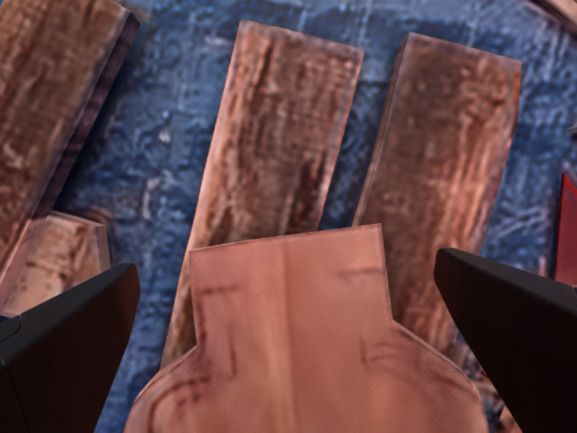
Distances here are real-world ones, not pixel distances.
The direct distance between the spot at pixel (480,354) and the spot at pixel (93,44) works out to 16.8 cm.
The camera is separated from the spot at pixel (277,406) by 15.3 cm.
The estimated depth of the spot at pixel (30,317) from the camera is 7.2 cm.
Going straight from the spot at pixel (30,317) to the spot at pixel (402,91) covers 14.9 cm.
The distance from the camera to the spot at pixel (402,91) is 16.2 cm.
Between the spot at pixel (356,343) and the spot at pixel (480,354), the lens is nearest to the spot at pixel (480,354).
